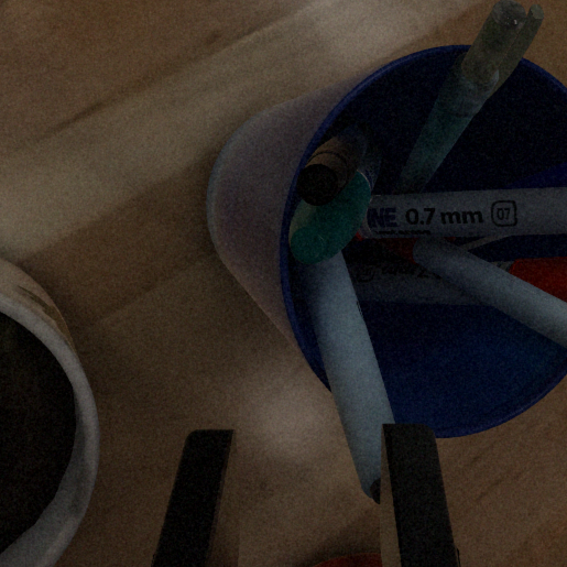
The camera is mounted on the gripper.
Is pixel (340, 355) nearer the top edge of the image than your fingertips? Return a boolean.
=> True.
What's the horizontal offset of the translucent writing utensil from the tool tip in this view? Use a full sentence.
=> To line the gripper up with the translucent writing utensil, it needs to move 3.3 centimetres right.
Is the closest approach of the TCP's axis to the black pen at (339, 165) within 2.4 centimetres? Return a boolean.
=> False
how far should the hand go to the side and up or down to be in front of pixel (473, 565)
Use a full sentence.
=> The alignment correction needed for pixel (473, 565) in the gripper frame is 5.4 centimetres right and 14.9 centimetres down.
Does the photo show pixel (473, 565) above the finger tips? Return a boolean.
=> False.
